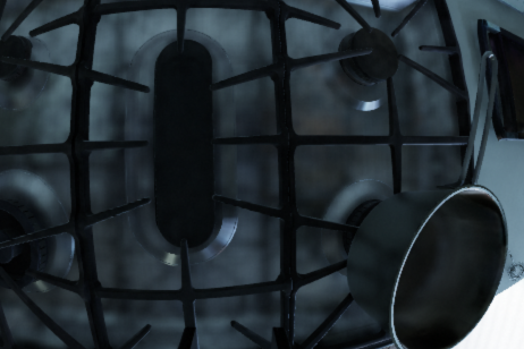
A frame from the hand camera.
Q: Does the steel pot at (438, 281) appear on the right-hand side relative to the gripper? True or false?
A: True.
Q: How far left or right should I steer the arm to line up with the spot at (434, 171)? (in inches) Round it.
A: It's 12 inches to the right.
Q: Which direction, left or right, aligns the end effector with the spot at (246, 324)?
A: Right, that's it.
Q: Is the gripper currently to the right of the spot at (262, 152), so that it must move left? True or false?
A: False.
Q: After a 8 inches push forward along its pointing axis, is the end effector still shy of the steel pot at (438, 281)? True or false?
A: False.
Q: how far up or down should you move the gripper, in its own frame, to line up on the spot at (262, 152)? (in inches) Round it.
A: The up/down move of the end effector in its own frame that lines it up with the spot at (262, 152) is 5 inches up.
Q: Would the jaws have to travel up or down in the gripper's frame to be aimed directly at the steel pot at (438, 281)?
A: You'd move down.
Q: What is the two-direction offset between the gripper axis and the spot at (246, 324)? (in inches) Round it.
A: It's 1 inch to the right and 4 inches down.
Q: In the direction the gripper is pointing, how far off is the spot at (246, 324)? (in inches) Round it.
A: It's 7 inches.
